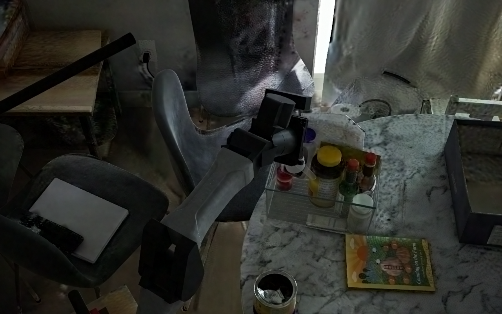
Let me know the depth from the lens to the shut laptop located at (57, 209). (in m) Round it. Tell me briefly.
1.8 metres, roughly.

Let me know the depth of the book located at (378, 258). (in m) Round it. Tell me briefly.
1.3 metres, roughly.

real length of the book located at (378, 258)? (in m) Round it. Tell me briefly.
It comes to about 0.2 metres.

